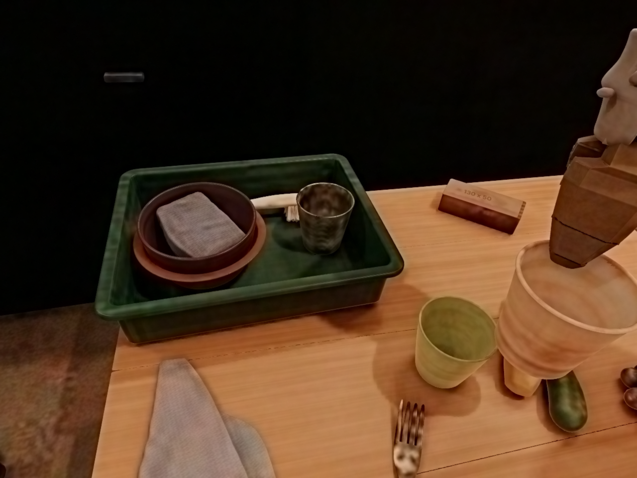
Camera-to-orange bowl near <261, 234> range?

526 millimeters

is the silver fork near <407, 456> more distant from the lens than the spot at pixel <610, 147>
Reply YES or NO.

YES

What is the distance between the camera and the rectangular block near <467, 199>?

652 millimeters

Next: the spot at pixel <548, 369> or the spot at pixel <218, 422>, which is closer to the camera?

the spot at pixel <548, 369>

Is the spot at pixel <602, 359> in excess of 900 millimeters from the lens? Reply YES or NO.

NO

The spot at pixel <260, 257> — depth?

575 millimeters

